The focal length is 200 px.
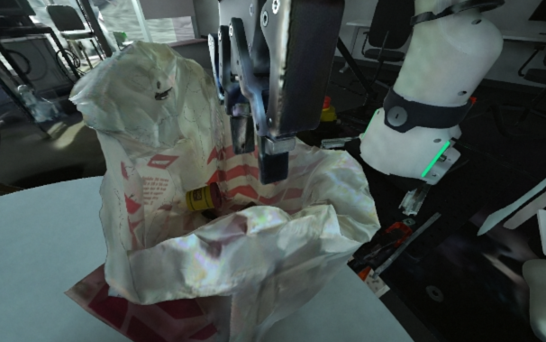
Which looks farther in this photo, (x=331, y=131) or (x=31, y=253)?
(x=331, y=131)

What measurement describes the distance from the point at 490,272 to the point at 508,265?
0.04m

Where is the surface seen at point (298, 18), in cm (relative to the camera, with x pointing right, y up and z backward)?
(0.9, 5.7, -7.4)

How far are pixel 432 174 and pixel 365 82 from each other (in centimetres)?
46.4

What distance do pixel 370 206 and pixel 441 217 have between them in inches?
10.28

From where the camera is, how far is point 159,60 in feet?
0.69

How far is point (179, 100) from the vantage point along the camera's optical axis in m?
0.23

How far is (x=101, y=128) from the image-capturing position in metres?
0.14

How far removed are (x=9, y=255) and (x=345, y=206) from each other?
0.50 m

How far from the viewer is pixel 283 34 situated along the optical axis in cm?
7.6

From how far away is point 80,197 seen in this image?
1.243 feet

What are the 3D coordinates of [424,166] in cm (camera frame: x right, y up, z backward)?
(28.0, 0.8, -37.3)

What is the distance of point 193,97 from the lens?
255mm

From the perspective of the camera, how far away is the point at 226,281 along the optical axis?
0.13 meters

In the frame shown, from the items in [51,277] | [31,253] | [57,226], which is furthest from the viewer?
[57,226]

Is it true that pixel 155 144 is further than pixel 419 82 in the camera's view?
No

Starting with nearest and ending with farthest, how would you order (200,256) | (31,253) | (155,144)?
(200,256) → (155,144) → (31,253)

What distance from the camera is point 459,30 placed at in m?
0.27

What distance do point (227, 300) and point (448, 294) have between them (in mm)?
304

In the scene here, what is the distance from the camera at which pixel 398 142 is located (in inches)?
14.53

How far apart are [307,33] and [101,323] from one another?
372 millimetres

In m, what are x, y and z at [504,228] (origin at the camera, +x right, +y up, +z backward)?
(0.409, -0.103, -0.362)
